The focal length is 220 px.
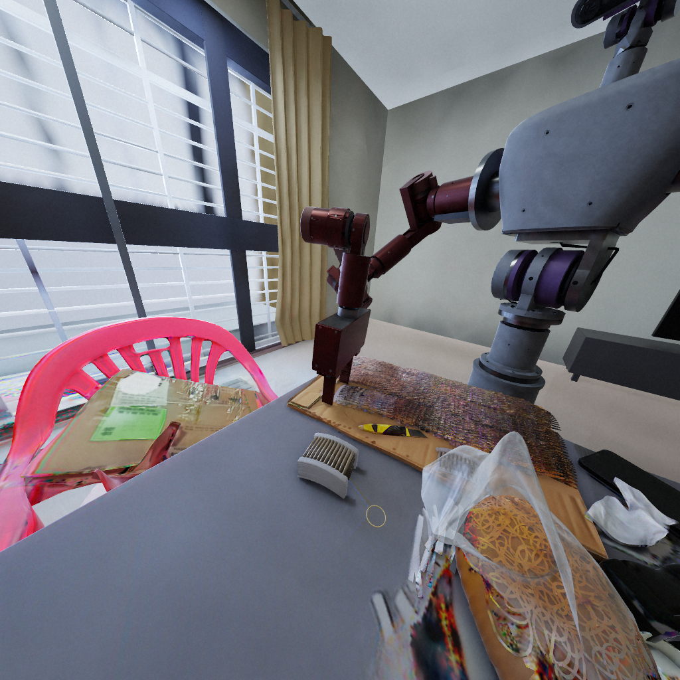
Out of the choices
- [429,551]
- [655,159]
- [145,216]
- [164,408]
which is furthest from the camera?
[145,216]

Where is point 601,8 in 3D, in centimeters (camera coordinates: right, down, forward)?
(42.5, -53.9, 35.3)

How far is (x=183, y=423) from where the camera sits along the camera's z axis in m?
0.569

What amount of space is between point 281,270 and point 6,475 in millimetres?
1883

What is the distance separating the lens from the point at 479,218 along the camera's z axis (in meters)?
0.558

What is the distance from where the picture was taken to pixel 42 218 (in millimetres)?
1048

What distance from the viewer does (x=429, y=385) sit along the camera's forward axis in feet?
1.610

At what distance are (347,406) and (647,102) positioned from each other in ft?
2.133

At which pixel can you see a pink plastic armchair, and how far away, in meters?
[34,422], 0.463 meters

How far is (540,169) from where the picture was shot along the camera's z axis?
0.417m

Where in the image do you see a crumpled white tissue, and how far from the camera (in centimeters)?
[648,533], 23.8 centimeters

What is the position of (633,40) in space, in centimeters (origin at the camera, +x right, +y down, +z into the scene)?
(47.6, -48.6, 35.2)

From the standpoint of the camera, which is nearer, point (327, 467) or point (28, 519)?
point (327, 467)

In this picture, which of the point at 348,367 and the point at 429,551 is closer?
the point at 429,551

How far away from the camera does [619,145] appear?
1.113ft

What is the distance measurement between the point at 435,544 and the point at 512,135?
2.394 ft

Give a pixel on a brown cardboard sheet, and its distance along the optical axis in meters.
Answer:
[308, 398], 0.435 meters

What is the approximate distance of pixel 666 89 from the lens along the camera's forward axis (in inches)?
11.89

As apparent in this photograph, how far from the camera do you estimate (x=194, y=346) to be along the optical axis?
0.729 meters

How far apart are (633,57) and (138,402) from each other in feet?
3.927
